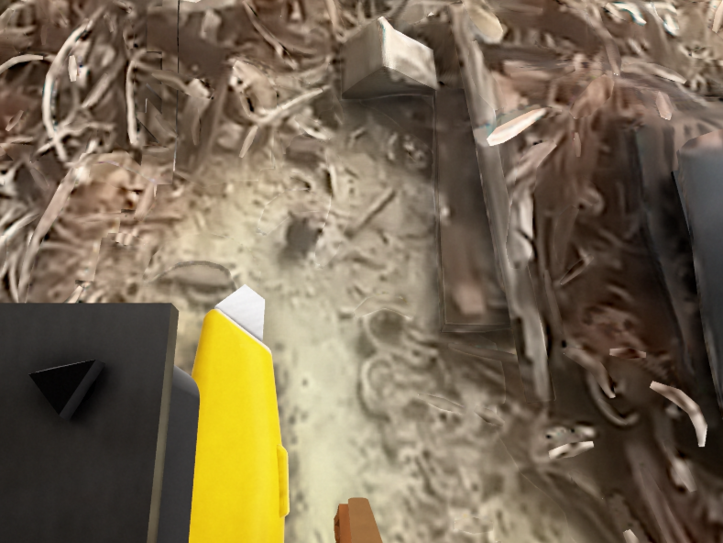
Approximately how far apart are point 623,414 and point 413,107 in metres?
0.116

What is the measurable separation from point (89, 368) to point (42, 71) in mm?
182

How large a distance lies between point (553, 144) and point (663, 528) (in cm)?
10.2

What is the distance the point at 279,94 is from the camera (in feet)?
0.598

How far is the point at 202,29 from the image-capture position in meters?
0.179

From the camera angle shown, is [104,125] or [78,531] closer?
[78,531]

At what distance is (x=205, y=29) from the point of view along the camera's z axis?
17.8cm

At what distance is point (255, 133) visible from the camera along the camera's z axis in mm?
167

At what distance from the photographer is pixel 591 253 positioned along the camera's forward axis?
0.503 ft

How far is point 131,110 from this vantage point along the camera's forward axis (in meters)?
0.170

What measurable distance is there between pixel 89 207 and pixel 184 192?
0.030m

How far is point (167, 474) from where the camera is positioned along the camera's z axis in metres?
0.042

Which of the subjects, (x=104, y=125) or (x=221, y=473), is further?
(x=104, y=125)

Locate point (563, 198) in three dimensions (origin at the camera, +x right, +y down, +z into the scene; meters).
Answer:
(0.058, -0.021, 0.157)

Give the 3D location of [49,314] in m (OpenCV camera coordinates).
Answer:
(-0.021, 0.003, 0.033)

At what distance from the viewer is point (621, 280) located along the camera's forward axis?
0.478 feet

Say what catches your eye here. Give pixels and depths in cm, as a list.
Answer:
- offcut [487, 309]: 15.3 cm

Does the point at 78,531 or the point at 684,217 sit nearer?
the point at 78,531
